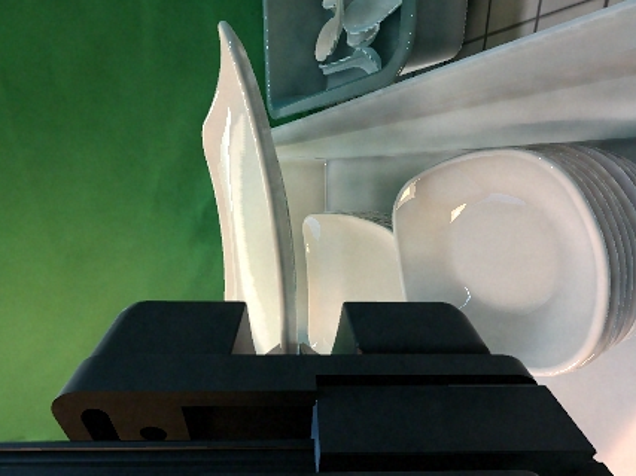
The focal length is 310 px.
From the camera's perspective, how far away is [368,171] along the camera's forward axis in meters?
0.418

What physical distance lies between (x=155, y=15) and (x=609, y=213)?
1.756 ft

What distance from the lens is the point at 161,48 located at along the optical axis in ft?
1.392

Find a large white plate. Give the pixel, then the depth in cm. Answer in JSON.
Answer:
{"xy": [259, 222], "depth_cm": 20.8}

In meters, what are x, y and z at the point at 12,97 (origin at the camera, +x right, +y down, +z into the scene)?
(-0.384, -0.177, 0.362)

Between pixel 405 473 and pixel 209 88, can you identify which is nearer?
pixel 405 473

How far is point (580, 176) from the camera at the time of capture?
148 millimetres

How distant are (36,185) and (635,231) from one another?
58.8cm

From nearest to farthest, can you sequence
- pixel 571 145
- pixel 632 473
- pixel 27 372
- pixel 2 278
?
pixel 571 145 < pixel 632 473 < pixel 2 278 < pixel 27 372

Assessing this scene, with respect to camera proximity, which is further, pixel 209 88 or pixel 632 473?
pixel 209 88

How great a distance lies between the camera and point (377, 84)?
0.255m

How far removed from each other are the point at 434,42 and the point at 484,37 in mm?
48

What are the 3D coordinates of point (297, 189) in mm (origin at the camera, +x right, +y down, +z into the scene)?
(-37, -80, 506)

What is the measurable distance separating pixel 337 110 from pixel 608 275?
0.169m

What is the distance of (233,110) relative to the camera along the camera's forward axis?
23.6 cm

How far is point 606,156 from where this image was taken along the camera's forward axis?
168 mm

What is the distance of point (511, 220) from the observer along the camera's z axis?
194 millimetres

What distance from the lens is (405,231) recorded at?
24.1 centimetres
